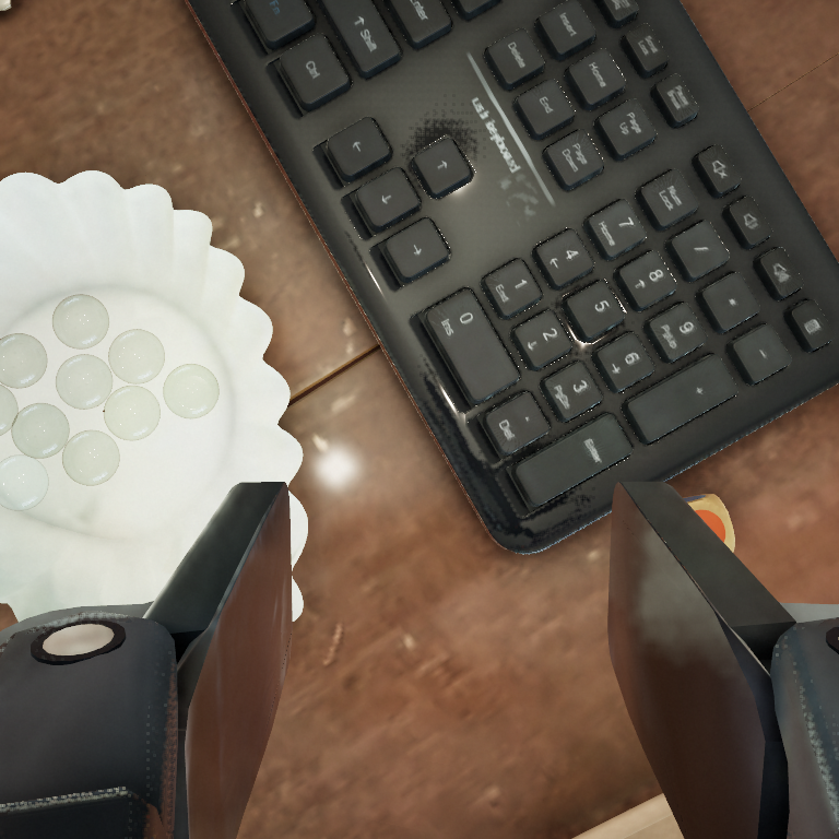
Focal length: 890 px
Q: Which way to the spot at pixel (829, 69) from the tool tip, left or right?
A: right
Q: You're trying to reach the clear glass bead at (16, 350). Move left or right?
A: left
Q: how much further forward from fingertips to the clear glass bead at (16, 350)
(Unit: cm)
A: 18.5 centimeters
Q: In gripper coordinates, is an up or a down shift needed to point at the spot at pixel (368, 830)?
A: down
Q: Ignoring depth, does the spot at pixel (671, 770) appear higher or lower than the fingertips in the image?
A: lower
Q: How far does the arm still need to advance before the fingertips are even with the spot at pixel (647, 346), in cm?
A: 18.4 centimeters
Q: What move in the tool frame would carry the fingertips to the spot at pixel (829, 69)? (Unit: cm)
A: right 14.1 centimeters; up 9.0 centimeters; forward 23.6 centimeters
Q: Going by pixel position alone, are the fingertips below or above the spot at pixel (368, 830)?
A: above
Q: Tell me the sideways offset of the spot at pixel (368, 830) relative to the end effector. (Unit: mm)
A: left 20 millimeters
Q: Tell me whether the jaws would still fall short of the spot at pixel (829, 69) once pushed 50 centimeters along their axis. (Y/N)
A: N
